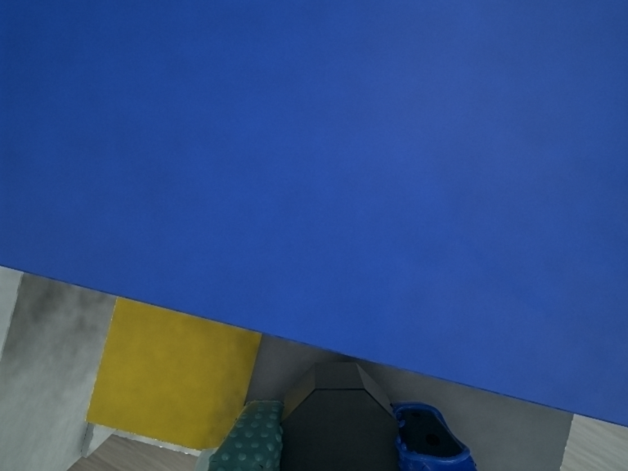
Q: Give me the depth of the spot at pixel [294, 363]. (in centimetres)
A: 12.8 cm
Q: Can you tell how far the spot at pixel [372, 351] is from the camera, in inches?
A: 2.5 in
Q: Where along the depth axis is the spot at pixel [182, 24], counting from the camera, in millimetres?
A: 61 mm
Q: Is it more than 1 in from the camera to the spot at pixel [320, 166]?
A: yes
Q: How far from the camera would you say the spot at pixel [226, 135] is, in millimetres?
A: 62 mm
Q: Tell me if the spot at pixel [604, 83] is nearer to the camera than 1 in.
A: no
